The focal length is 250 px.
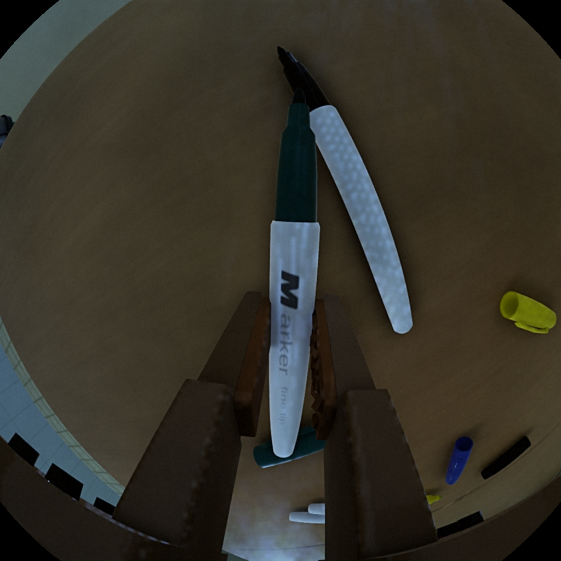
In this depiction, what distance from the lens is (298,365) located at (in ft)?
0.211

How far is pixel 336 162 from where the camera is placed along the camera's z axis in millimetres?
72

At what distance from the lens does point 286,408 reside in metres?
0.069

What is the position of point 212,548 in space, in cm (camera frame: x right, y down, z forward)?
(-0.9, 3.7, 1.8)

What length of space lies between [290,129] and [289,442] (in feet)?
0.317

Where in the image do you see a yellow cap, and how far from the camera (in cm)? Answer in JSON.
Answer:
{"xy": [525, 306], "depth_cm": 7.4}

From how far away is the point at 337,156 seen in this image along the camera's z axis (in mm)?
71

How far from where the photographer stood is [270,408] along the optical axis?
73 millimetres

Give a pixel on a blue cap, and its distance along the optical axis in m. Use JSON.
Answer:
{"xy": [458, 463], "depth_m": 0.098}

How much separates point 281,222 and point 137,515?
0.057 meters

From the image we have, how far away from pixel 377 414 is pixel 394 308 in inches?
2.43

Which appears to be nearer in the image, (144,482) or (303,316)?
(144,482)

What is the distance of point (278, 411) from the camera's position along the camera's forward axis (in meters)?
0.070

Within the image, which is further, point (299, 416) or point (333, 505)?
point (299, 416)

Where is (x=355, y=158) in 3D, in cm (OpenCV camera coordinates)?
(2.4, -3.9, 7.0)

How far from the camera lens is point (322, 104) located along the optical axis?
0.067 meters

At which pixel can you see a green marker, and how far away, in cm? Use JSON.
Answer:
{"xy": [290, 300], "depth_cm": 5.8}

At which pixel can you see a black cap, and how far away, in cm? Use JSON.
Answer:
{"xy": [484, 470], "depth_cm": 11.6}

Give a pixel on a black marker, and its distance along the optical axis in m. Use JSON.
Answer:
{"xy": [372, 220], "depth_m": 0.074}

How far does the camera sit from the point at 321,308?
61mm

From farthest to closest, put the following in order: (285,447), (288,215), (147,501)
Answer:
(285,447)
(288,215)
(147,501)

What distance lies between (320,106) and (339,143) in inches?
0.60
